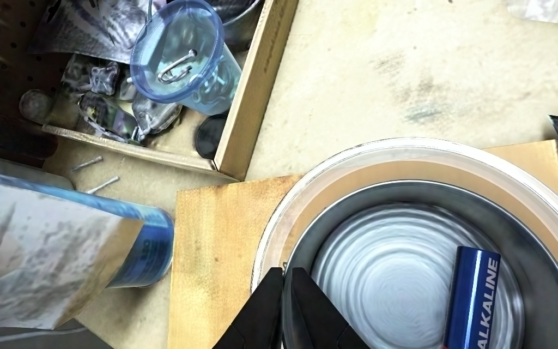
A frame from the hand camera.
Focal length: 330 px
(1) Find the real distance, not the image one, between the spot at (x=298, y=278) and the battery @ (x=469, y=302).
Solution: about 6.1 centimeters
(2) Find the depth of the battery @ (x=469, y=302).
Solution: about 11.4 centimeters
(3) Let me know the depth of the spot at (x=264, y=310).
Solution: about 8.8 centimeters
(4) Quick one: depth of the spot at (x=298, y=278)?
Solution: about 10.5 centimeters
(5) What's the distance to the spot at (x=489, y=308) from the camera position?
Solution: about 11.3 centimeters
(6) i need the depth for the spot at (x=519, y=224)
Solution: about 10.0 centimeters
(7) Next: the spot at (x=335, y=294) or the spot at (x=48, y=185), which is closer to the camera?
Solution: the spot at (x=335, y=294)
